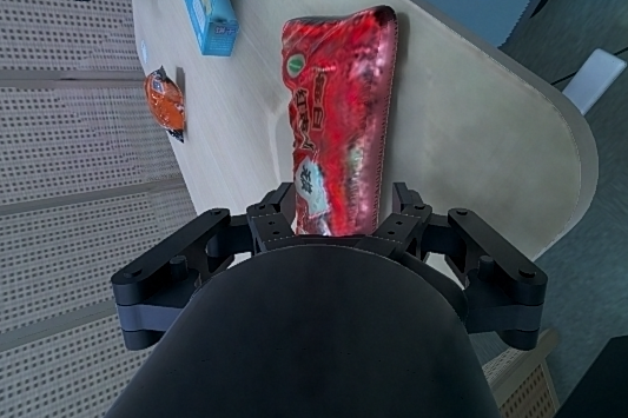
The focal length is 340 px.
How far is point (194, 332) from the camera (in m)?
0.05
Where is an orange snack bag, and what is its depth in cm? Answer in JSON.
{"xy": [172, 110], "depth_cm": 75.4}
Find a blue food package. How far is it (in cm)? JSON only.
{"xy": [216, 12], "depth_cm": 43.9}
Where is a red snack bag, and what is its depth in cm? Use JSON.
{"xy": [357, 86], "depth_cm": 22.6}
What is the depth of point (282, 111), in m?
0.39
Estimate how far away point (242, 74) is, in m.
0.47
